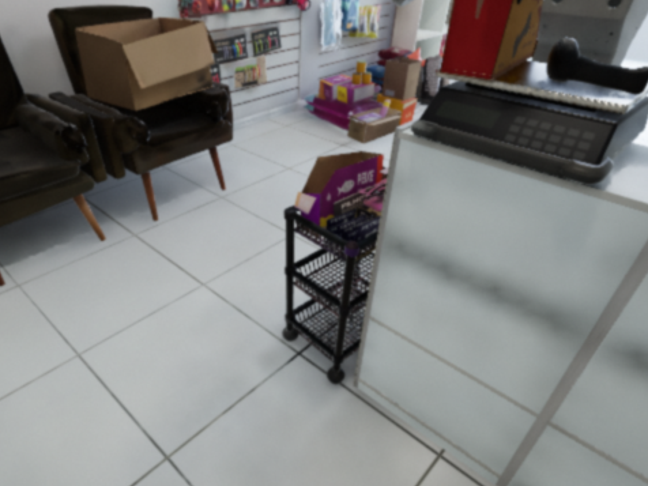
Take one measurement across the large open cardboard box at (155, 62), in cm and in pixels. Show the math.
Actual size ≈ 62.3 cm
Edges: (83, 72), (212, 56)
Apparent size = sqrt((212 - 83)^2 + (72 - 56)^2) = 130 px
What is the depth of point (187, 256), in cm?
207.5
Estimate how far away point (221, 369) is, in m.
1.540
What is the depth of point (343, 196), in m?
1.313
